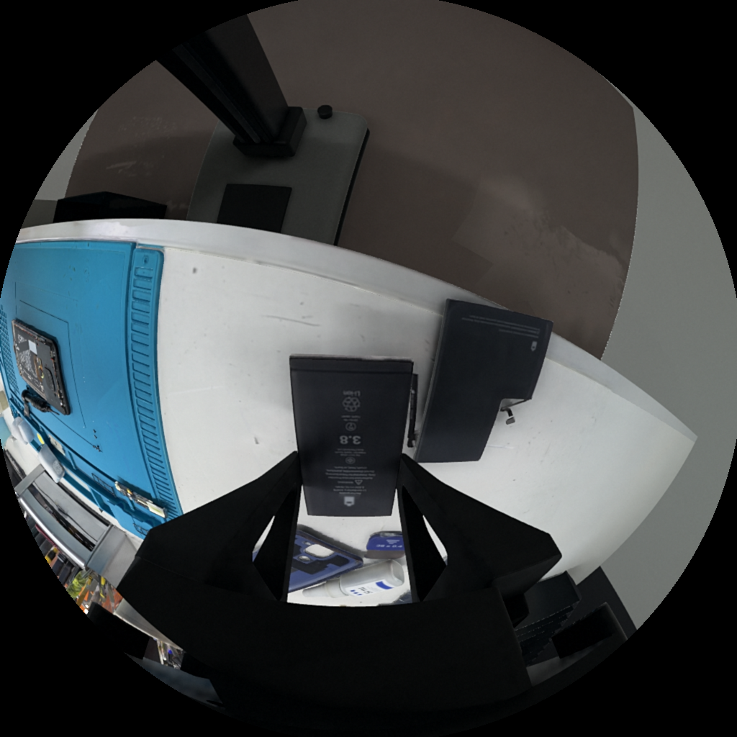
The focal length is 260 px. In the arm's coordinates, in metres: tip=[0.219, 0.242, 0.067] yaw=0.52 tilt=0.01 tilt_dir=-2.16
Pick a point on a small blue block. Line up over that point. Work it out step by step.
Small blue block: pixel (386, 543)
Going straight down, the gripper lands at: (350, 429)
Offset right in the picture ≈ 0.029 m
Offset up in the picture ≈ -0.108 m
Picture right, in the arm's axes = (cos(yaw), sin(yaw)) = (cos(0.52), sin(0.52)) = (0.868, 0.497)
Picture up, in the arm's axes = (-sin(yaw), cos(yaw)) = (-0.497, 0.868)
Move = offset right × picture right + offset up × picture up = 0.029 × (0.868, 0.497) + (-0.108) × (-0.497, 0.868) = (0.079, -0.079) m
Target = tip + move = (0.219, 0.242) + (0.079, -0.079) = (0.298, 0.163) m
Length of the move = √(0.079² + (-0.079)²) = 0.112 m
Lined up to begin with (within 0.02 m)? 0.112 ≥ 0.02, so no
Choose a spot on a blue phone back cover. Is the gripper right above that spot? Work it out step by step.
Blue phone back cover: pixel (315, 568)
Going straight down, the gripper lands at: (350, 429)
Offset right in the picture ≈ -0.032 m
Offset up in the picture ≈ -0.166 m
Picture right, in the arm's axes = (cos(yaw), sin(yaw)) = (cos(0.52), sin(0.52)) = (0.868, 0.497)
Picture up, in the arm's axes = (-sin(yaw), cos(yaw)) = (-0.497, 0.868)
Move = offset right × picture right + offset up × picture up = -0.032 × (0.868, 0.497) + (-0.166) × (-0.497, 0.868) = (0.055, -0.160) m
Target = tip + move = (0.219, 0.242) + (0.055, -0.160) = (0.274, 0.082) m
Length of the move = √(0.055² + (-0.160)²) = 0.169 m
Lined up (within 0.02 m)? 0.169 ≥ 0.02, so no
